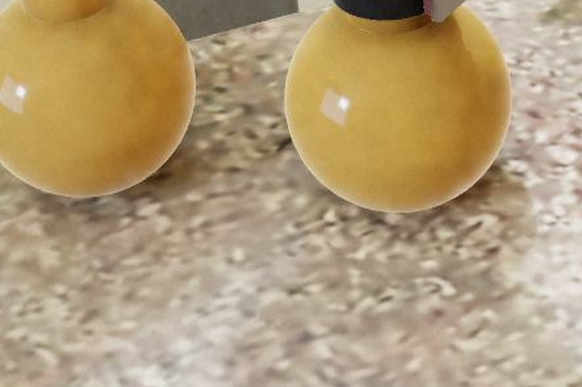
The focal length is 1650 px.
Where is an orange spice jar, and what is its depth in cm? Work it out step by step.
Location: (360, 100)
Endpoints: (285, 109), (512, 107)
Apparent size = sqrt((512 - 285)**2 + (109 - 107)**2) = 227 px
Physical size ~ 7.9 cm
Distance from the camera = focal length * physical size / apparent size = 1650 * 7.9 / 227 = 57.4 cm
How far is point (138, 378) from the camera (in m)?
0.533
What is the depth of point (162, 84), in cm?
58.7
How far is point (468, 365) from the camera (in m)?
0.530
